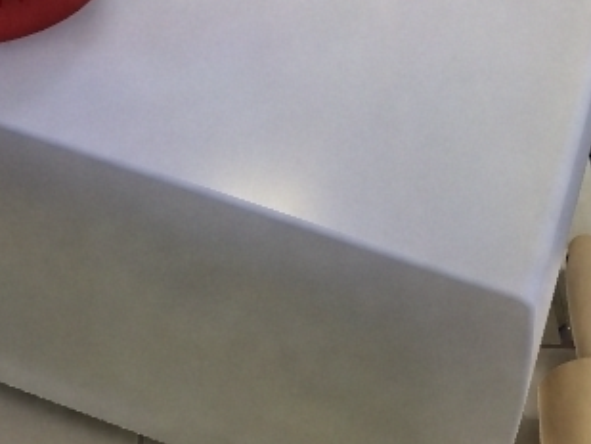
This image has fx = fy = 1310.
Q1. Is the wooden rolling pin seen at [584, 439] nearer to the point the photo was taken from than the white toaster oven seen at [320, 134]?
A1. nope

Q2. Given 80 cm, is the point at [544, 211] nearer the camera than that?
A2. yep

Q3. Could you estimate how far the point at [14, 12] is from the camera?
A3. Its depth is about 48.0 cm.

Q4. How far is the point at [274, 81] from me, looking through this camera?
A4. Estimated at 49.0 cm.

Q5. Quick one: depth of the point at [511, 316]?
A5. About 44.6 cm from the camera.

